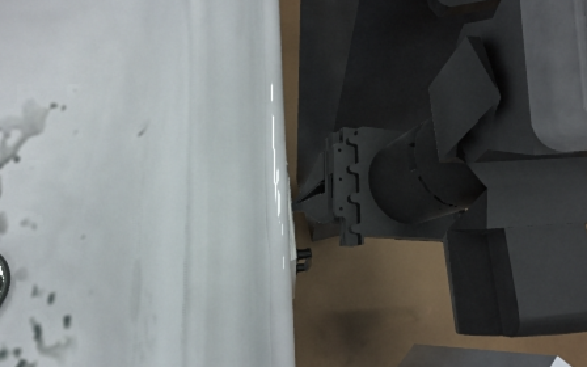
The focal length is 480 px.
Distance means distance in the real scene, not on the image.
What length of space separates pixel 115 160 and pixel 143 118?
4.1cm

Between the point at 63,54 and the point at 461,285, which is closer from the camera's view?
the point at 461,285

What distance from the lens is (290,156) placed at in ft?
3.443

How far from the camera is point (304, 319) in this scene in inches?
37.27

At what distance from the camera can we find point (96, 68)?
15.43 inches

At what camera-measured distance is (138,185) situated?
0.353 m

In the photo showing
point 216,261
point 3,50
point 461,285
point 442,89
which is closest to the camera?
point 442,89

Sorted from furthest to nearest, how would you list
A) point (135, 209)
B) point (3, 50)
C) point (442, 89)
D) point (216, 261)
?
point (3, 50) → point (135, 209) → point (216, 261) → point (442, 89)

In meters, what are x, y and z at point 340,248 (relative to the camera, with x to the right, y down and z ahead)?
(0.097, 0.135, 0.989)

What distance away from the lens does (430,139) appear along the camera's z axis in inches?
9.72

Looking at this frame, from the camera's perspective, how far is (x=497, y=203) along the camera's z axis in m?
0.197

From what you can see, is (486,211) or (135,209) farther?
(135,209)

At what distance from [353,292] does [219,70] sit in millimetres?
762

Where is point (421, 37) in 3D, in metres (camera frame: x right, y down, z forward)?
(0.090, -0.103, 0.330)

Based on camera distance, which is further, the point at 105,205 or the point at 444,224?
the point at 105,205

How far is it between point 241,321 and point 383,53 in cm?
21.3

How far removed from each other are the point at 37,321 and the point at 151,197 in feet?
0.429

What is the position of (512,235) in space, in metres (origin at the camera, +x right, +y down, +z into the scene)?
(0.090, 0.021, 0.194)

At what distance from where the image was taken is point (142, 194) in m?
0.346

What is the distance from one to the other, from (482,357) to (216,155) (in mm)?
352

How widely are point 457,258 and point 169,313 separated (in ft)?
0.527

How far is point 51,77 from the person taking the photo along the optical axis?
0.397 metres

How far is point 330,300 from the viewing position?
0.957 m
